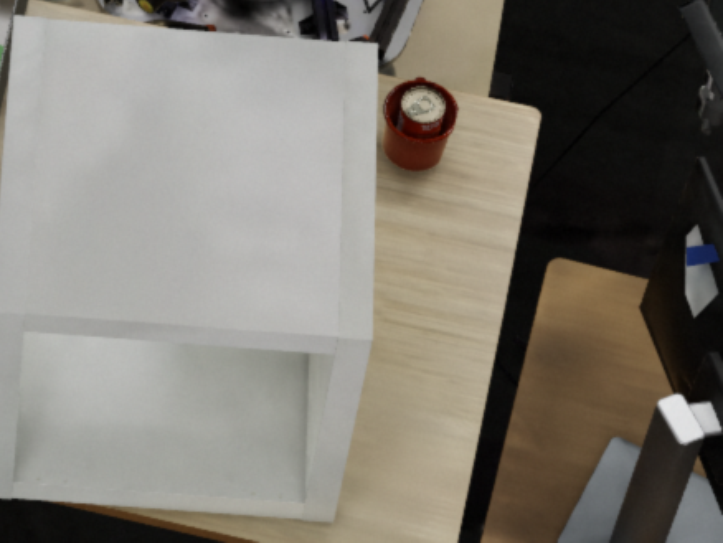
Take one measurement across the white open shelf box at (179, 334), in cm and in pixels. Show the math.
True size ≈ 55.7 cm
Opposite edges: (167, 509), (202, 31)
Size in pixels = √((202 − 167)² + (509 − 31)²) = 479 px
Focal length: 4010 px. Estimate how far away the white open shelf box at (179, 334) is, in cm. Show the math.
Depth = focal length × true size ÷ size in pixels = 4010 × 55.7 ÷ 479 = 466.3 cm
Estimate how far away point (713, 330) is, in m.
4.694
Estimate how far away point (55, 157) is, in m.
4.375
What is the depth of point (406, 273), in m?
4.818
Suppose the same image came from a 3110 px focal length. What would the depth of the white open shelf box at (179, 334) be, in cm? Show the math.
Depth = focal length × true size ÷ size in pixels = 3110 × 55.7 ÷ 479 = 361.6 cm
